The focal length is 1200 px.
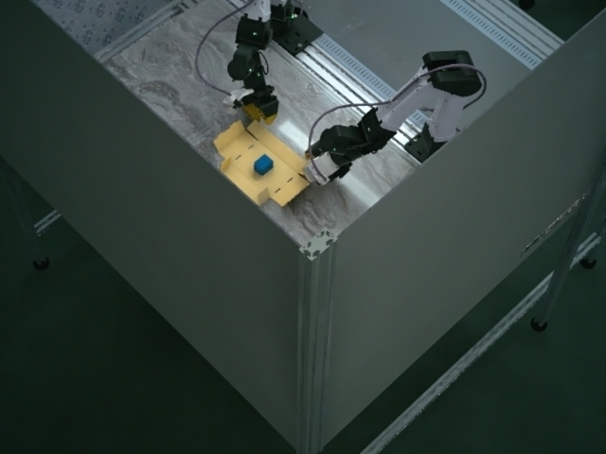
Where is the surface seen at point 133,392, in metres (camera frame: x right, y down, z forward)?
(-0.513, 0.501, 3.632)

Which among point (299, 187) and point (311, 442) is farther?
point (299, 187)

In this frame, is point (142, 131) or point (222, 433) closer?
point (142, 131)

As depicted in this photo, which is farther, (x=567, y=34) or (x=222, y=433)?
(x=567, y=34)

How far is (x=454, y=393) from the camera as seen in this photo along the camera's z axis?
3.64 metres

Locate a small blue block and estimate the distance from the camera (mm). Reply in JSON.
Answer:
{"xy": [263, 166], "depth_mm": 3076}

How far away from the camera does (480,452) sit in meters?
3.55

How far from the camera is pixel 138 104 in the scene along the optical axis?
211.1 cm

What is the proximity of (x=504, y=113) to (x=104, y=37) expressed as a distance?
1519 millimetres

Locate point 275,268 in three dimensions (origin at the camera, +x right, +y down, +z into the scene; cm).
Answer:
(-4.9, 7.2, 210.6)

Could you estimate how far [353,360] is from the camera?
2.53 metres

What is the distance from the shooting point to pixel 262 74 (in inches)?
121.87

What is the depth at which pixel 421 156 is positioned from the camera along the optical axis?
10.251 ft

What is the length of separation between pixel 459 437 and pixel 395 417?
0.20 m

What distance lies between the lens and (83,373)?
3662 millimetres

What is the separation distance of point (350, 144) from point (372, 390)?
59.0 centimetres

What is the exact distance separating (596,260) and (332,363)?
169.9 centimetres

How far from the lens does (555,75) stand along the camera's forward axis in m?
2.24
